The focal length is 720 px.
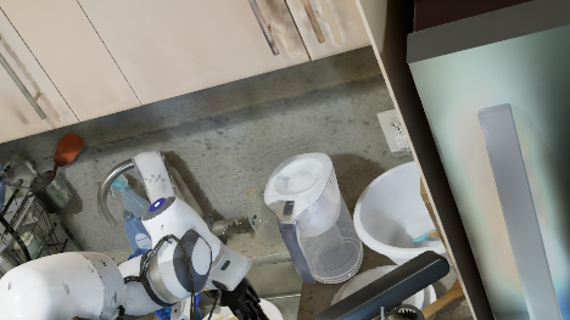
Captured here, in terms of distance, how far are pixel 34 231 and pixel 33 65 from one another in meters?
0.880

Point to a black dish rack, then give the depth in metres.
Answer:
(1, 228), 1.892 metres

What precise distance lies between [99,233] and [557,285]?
1.477 meters

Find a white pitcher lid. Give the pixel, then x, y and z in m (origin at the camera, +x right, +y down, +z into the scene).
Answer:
(291, 179), at (0.014, 0.042, 1.571)

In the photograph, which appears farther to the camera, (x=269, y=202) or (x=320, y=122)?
(x=320, y=122)

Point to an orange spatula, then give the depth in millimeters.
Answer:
[65,146], 1802 millimeters

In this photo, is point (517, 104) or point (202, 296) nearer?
point (517, 104)

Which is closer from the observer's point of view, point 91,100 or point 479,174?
point 479,174

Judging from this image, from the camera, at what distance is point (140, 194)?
1.888 m

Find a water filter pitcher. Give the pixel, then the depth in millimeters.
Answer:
(325, 243), 1544 millimeters

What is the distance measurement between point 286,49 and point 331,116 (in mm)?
438

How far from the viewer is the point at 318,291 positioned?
163.2 centimetres

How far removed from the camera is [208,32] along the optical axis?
1.212 m

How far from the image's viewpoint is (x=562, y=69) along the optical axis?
0.616 metres

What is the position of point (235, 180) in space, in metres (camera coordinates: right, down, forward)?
(-0.124, 0.052, 1.803)

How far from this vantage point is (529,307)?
72.9 cm

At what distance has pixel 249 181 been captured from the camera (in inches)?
70.83

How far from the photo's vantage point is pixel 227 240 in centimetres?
189.0

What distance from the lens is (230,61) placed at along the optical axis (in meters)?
1.244

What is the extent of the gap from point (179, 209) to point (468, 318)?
624mm

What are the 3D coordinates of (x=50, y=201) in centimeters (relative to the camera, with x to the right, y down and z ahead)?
(-61.0, 10.8, 184.6)
